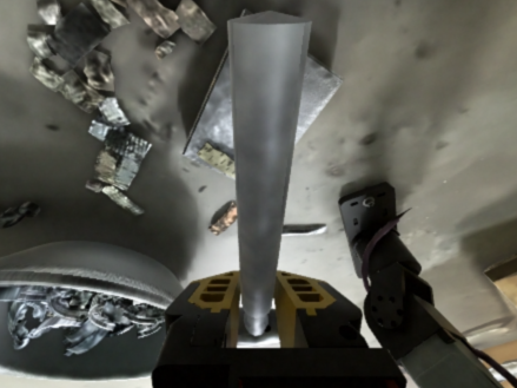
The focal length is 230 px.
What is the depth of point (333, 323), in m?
0.084
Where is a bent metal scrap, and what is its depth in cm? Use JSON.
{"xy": [8, 295], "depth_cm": 30.8}
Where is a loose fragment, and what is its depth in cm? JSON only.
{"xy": [190, 14], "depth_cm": 18.0}
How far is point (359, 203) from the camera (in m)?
0.301
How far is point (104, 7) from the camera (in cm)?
17.4
